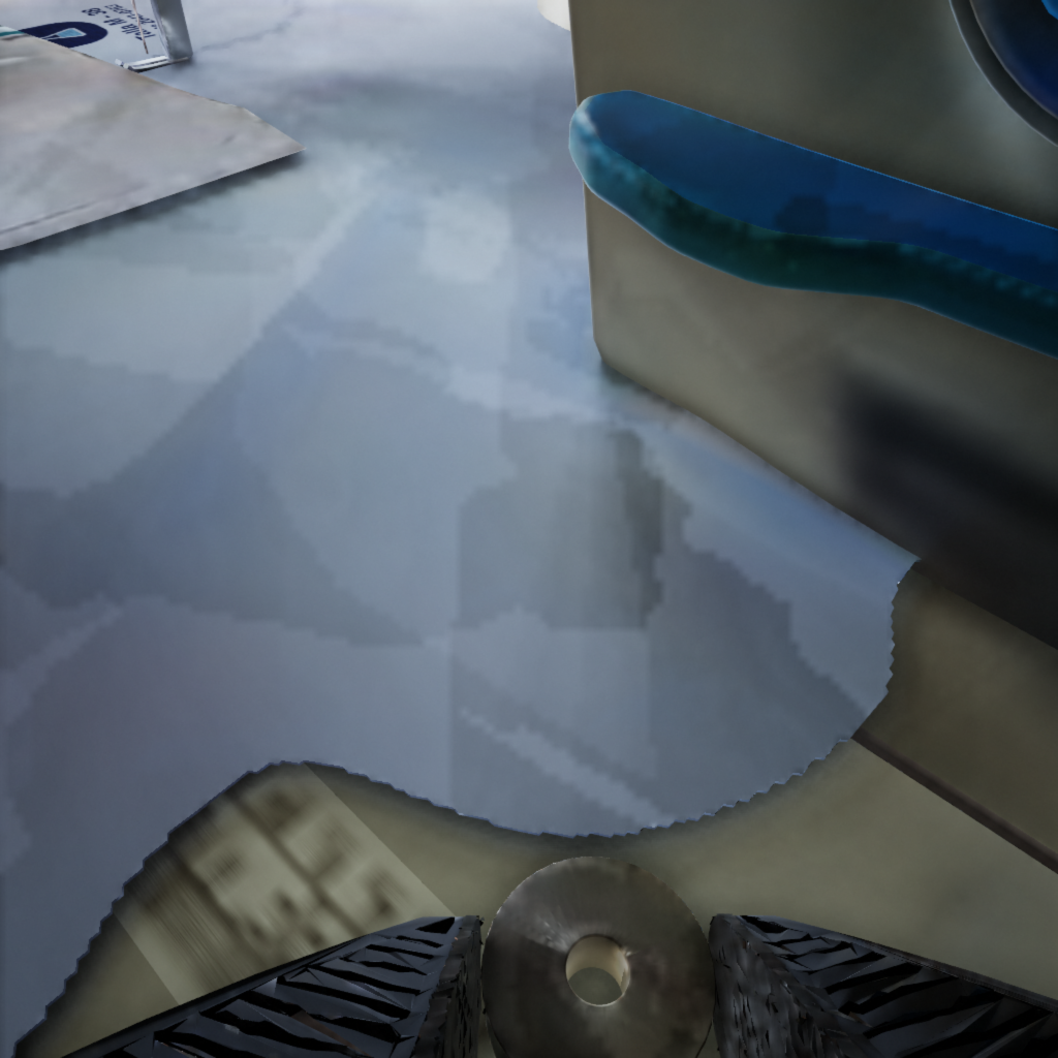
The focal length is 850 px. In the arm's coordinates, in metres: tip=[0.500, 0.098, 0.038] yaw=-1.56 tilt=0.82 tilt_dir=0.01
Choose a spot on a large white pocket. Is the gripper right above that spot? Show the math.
Large white pocket: at (114, 153)
Where the gripper would land: (582, 1037)
Error right in the image ≈ -0.138 m
Error up in the image ≈ 0.248 m
Image right, in the arm's axes = (cos(yaw), sin(yaw)) = (cos(-1.56), sin(-1.56)) = (0.011, -1.000)
Image up, in the arm's axes = (-sin(yaw), cos(yaw)) = (1.000, 0.011)
Move = error right × image right + error up × image up = -0.138 × (0.011, -1.000) + 0.248 × (1.000, 0.011) = (0.246, 0.141) m
New position = tip + move = (0.500, 0.098) + (0.246, 0.141) = (0.746, 0.239) m
Distance to move = √(0.246² + 0.141²) = 0.284 m
Lined up (within 0.02 m)? 0.284 ≥ 0.02, so no
